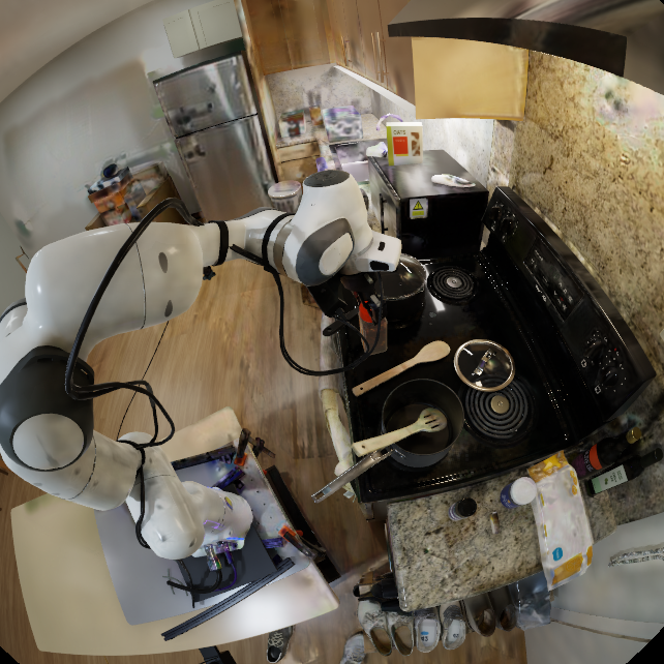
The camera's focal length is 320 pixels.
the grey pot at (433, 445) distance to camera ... 689 mm
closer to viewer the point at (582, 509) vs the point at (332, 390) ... the point at (582, 509)
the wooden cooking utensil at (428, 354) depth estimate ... 848 mm
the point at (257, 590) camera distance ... 586 mm
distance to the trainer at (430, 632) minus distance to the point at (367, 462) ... 98 mm
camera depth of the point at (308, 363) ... 1978 mm
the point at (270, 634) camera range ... 978 mm
